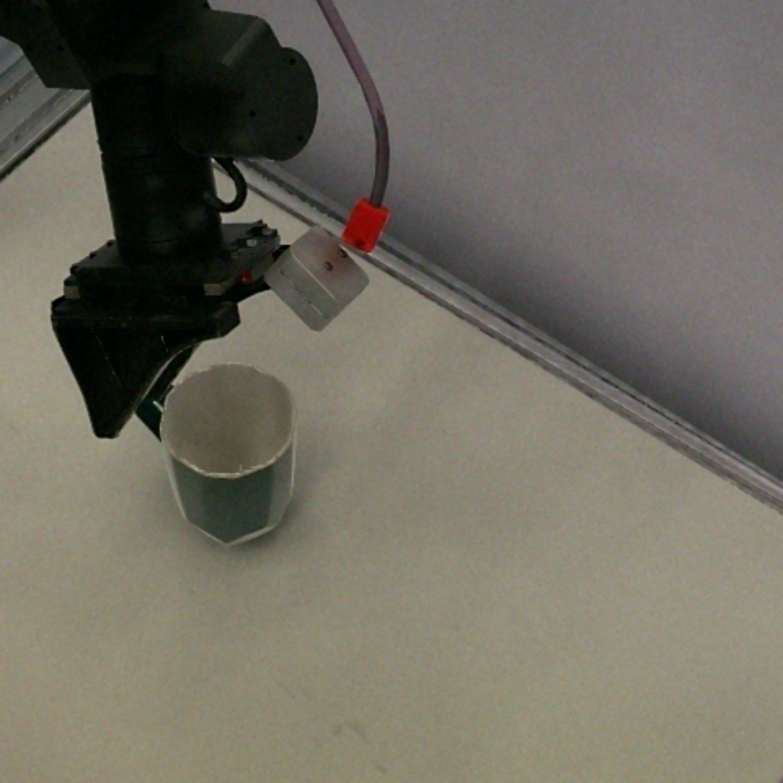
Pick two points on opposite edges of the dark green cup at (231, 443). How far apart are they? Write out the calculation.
Physical size: about 11.7 cm
Edge pixels: (196, 370), (271, 528)
Size in the image = sqrt((271 - 196)^2 + (528 - 370)^2) = 175 px
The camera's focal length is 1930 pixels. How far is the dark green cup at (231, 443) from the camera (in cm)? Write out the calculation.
Distance = focal length * physical size / size in the image = 1930 * 11.7 / 175 = 129.0 cm
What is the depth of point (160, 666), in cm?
122.3
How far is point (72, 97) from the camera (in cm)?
146.8
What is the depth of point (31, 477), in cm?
129.0
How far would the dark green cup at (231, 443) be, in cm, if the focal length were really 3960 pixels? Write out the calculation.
Distance = focal length * physical size / size in the image = 3960 * 11.7 / 175 = 264.8 cm
